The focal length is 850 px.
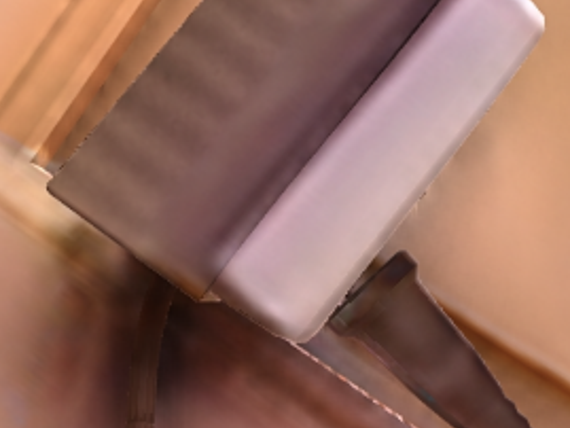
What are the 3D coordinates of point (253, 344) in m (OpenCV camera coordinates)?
(-0.007, 0.028, 0.188)

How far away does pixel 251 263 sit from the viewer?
0.489ft

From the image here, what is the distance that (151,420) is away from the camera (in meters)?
0.17

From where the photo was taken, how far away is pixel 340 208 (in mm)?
151

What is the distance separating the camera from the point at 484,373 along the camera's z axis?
0.16 metres

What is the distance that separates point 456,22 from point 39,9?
0.328ft

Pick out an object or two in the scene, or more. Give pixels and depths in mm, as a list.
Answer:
- small corded box (291, 179): 151 mm

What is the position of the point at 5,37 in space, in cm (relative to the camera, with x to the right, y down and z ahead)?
(-6.7, -4.2, 19.6)

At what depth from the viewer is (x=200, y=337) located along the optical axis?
186 millimetres

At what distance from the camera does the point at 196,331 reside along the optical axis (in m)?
0.19

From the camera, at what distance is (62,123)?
0.662 ft

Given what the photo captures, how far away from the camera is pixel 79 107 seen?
205 mm
